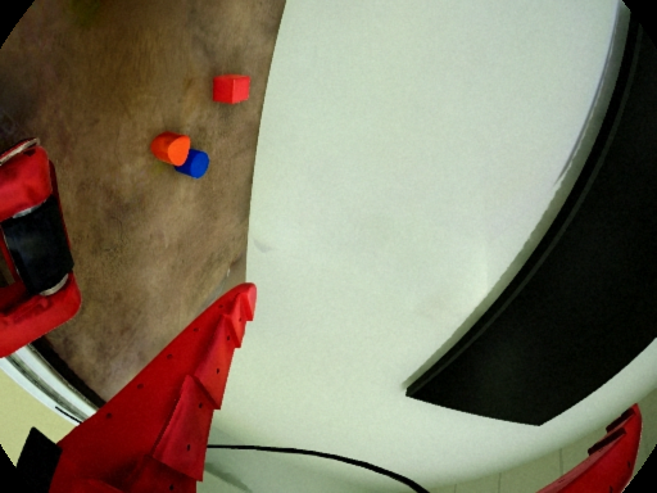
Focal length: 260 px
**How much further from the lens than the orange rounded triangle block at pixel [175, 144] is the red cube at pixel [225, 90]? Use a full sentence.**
In this image, the red cube at pixel [225, 90] is behind the orange rounded triangle block at pixel [175, 144] by roughly 48 millimetres.

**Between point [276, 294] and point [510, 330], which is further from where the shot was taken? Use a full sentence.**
When point [510, 330] and point [276, 294] are compared by camera distance, the farther is point [276, 294].

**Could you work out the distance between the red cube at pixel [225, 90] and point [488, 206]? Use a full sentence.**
Taking depth into account, the red cube at pixel [225, 90] and point [488, 206] are 480 millimetres apart.

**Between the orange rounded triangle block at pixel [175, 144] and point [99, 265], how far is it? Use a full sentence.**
In the real scene, point [99, 265] and the orange rounded triangle block at pixel [175, 144] are separated by 169 millimetres, point to point.

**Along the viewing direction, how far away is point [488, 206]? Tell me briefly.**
Measured from the camera, point [488, 206] is 430 millimetres away.

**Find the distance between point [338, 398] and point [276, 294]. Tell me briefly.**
From point [338, 398] to point [276, 294] it is 596 millimetres.

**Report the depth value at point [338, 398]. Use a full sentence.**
The estimated depth of point [338, 398] from the camera is 994 millimetres.

